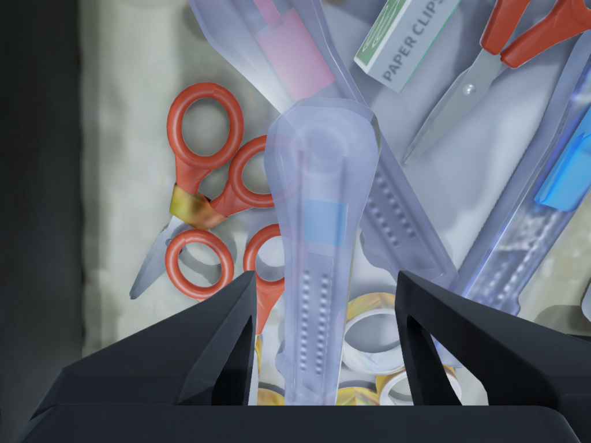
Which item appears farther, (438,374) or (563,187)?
(563,187)

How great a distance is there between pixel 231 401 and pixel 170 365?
53 millimetres

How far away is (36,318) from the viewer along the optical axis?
14.1 centimetres

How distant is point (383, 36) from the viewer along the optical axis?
12.0 centimetres

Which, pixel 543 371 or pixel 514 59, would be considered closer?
pixel 543 371

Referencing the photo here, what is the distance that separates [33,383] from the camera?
0.147 meters

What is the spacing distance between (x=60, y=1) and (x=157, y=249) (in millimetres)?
88

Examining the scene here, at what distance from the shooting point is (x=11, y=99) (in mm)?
107

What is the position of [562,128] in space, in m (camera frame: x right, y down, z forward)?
(0.086, -0.030, 0.145)

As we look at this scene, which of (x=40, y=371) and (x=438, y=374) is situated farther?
(x=40, y=371)

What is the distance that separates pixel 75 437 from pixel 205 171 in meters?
0.112

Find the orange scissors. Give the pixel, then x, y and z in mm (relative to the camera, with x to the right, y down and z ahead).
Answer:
[196,214], at (-36, -2, 165)

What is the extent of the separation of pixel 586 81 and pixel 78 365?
0.510ft

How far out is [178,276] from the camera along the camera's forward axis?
0.548ft

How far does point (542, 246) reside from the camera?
0.165m

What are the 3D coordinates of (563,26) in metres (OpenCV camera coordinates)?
(0.077, -0.056, 0.128)

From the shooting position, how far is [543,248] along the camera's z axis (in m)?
0.165

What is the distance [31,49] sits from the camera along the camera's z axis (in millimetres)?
113
